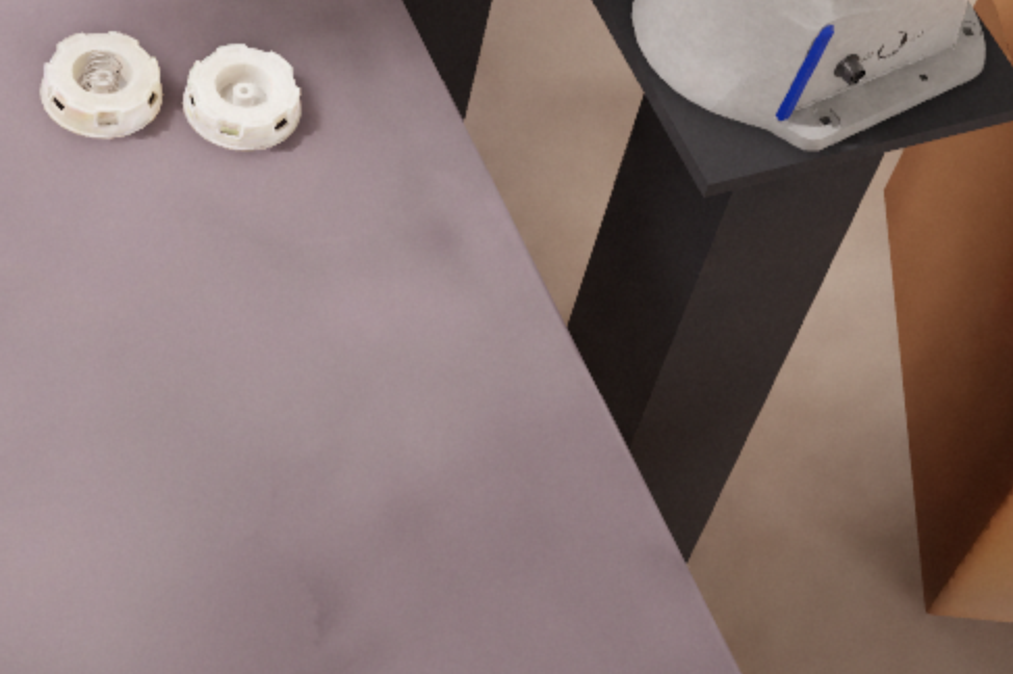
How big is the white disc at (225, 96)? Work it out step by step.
Physical span ≈ 6.4 cm
Edge pixels: (183, 96), (299, 96)
Span in the image = 299 - 183 = 116 px
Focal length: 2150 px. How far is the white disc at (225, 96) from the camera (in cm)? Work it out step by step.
Depth = focal length × physical span / span in the image = 2150 × 6.4 / 116 = 118.6 cm
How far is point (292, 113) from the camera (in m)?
1.203
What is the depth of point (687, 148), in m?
1.246
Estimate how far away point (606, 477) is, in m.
1.127
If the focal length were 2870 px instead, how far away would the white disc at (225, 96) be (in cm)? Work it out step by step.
Depth = focal length × physical span / span in the image = 2870 × 6.4 / 116 = 158.3 cm
